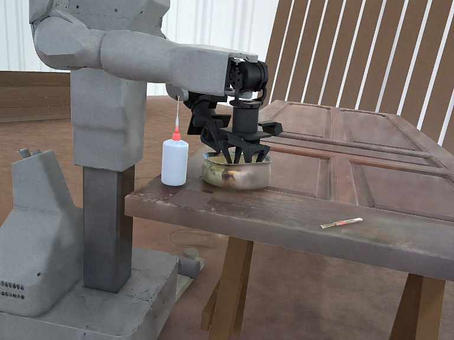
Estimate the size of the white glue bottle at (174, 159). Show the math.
Real size ≈ 9.6 cm
Edge pixels: (173, 185), (176, 140)
Size in the image = √((176 - 173)² + (185 - 140)²) = 45 px
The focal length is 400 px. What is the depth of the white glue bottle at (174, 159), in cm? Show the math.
Depth = focal length × real size / size in the image = 400 × 9.6 / 45 = 85.3 cm
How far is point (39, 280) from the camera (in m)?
1.108
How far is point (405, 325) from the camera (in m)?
1.252
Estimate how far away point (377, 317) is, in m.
1.709
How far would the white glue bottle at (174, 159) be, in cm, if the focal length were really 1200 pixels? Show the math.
Depth = focal length × real size / size in the image = 1200 × 9.6 / 45 = 256.0 cm
